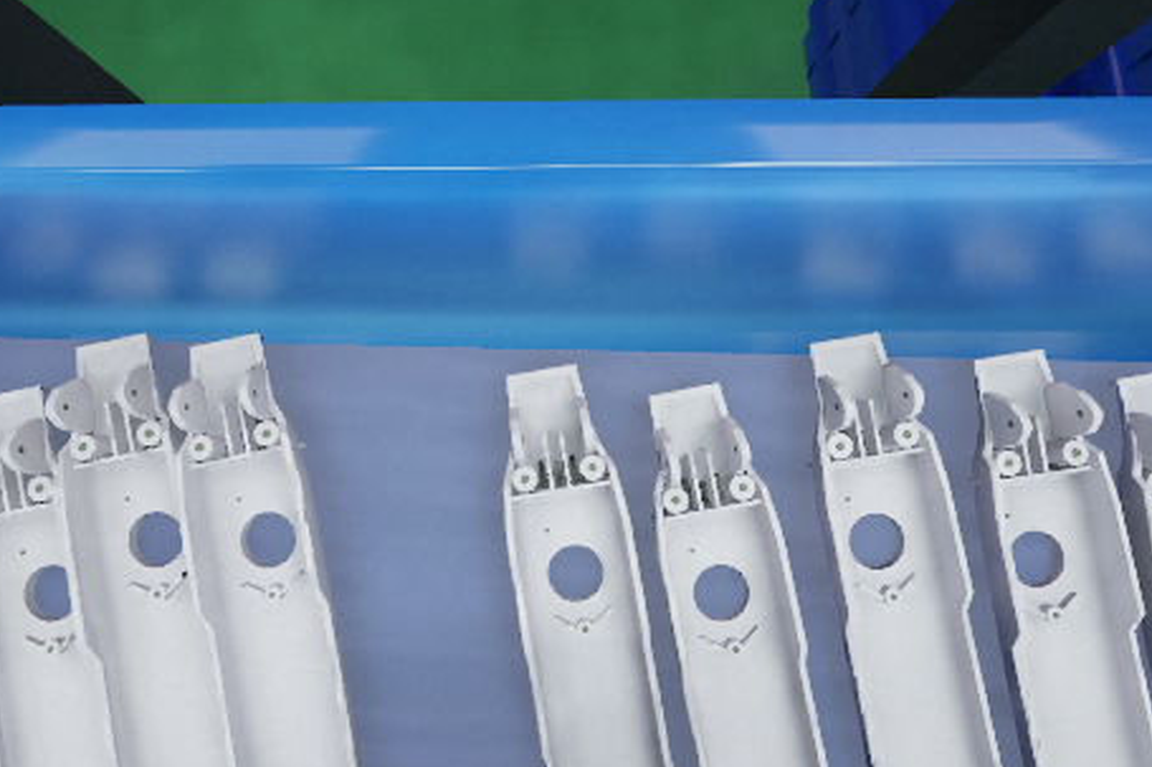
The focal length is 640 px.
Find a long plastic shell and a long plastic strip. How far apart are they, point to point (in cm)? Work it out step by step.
Long plastic shell: pixel (120, 489), depth ≈ 15.4 cm
Long plastic strip: pixel (1082, 755), depth ≈ 14.9 cm
Difference in the image plane ≈ 23.7 cm
Depth difference = 15.4 − 14.9 = 0.5 cm
Total distance = √(difference in the image plane² + depth difference²) = √(23.7² + 0.5²) = 23.7 cm
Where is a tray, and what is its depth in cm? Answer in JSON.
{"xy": [900, 31], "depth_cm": 67.8}
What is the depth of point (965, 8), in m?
0.303
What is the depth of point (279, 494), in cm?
15.4
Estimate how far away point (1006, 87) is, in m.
0.306
